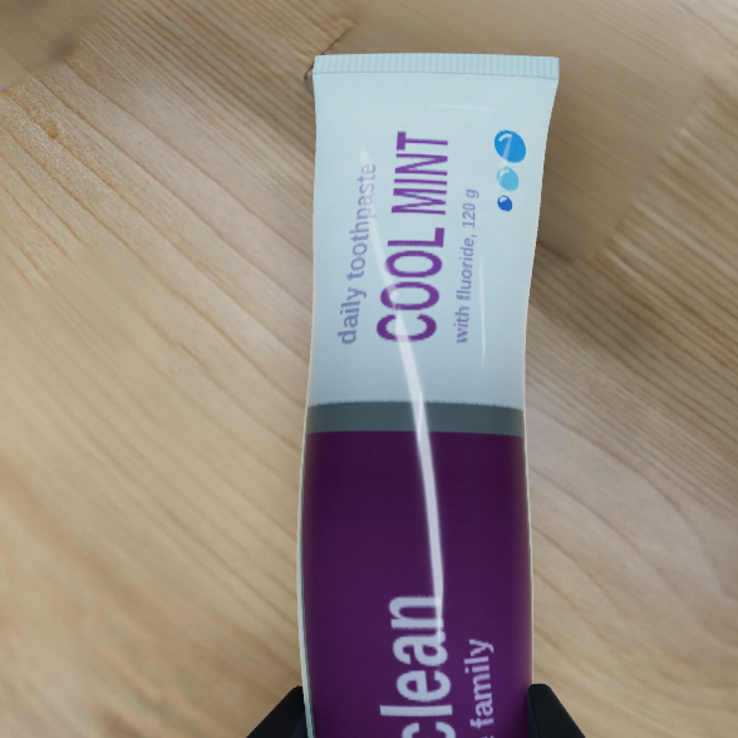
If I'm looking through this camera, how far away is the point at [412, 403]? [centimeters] Approx. 9.2 centimeters
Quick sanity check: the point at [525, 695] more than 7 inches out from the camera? No
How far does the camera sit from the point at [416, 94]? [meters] Approx. 0.106 meters
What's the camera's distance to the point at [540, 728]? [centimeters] Approx. 7.7 centimeters
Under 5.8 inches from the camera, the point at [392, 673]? Yes
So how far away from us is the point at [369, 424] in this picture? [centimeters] Approx. 9.2 centimeters
